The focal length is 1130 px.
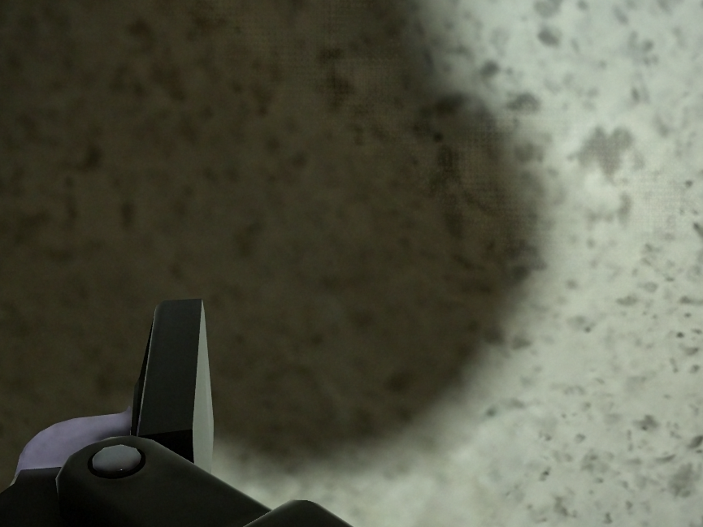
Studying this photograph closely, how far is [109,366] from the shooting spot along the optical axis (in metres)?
0.351

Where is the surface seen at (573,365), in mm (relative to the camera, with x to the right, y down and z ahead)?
(66, 30, 338)

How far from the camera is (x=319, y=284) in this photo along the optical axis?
0.336 meters

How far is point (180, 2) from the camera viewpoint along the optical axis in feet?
1.027

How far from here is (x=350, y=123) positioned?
12.60 inches

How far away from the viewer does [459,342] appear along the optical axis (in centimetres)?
33.8

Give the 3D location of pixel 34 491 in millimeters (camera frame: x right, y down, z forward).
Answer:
(-33, 23, 116)

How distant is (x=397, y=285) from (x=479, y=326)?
0.089 feet

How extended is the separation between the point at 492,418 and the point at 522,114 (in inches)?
3.70

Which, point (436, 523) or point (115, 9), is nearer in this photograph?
point (115, 9)

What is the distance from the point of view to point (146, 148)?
0.328m

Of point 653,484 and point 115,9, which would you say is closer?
point 115,9

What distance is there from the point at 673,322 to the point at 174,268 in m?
0.148

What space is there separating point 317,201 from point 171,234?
0.045 metres

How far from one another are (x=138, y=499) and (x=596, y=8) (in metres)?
0.235

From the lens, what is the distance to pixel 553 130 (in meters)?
0.316

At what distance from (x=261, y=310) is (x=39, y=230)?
7.1 centimetres

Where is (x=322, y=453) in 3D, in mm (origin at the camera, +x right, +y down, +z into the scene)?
(-9, 60, 355)

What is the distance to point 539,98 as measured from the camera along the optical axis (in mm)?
313

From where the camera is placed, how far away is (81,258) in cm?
34.1

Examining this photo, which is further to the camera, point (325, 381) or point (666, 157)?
point (325, 381)
